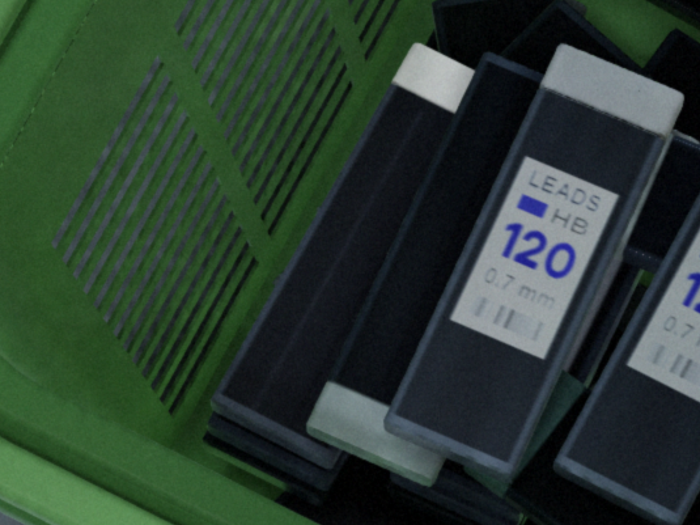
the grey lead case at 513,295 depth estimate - 110.2 cm.
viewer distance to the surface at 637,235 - 111.5 cm.
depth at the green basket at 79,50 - 98.0 cm.
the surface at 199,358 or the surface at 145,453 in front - The surface at 145,453.
